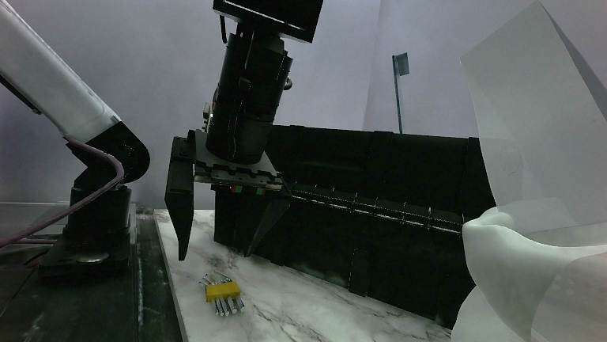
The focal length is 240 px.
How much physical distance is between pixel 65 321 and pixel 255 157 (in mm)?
201

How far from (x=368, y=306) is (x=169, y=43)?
70.0cm

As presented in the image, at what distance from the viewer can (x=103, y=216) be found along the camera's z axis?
301 millimetres

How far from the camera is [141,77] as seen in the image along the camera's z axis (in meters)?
0.572

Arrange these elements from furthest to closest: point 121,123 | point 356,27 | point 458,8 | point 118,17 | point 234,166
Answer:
point 356,27
point 458,8
point 118,17
point 121,123
point 234,166

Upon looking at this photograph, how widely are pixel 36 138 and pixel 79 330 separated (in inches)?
19.97

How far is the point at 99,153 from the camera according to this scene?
267mm

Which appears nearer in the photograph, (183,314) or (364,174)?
(183,314)

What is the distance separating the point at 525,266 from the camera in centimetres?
10.7

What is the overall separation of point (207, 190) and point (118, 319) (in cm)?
49.6

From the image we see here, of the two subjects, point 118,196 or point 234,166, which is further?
point 118,196

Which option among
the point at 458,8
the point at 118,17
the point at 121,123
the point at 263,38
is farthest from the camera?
the point at 458,8

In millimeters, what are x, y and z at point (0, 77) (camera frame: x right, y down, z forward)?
(-338, -104, 269)

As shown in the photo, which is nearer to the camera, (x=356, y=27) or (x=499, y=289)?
(x=499, y=289)

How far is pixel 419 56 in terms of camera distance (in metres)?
0.836

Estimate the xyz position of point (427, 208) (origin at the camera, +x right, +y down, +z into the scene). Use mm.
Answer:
(136, 41, 264)

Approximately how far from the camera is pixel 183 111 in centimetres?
62.9

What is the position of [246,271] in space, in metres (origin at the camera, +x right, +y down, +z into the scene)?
(-0.076, 0.133, 0.319)

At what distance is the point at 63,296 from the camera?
0.729 feet

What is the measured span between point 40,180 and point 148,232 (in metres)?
0.273

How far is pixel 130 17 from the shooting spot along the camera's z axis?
549 millimetres

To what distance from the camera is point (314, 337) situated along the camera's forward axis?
215mm

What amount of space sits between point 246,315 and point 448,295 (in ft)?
0.688
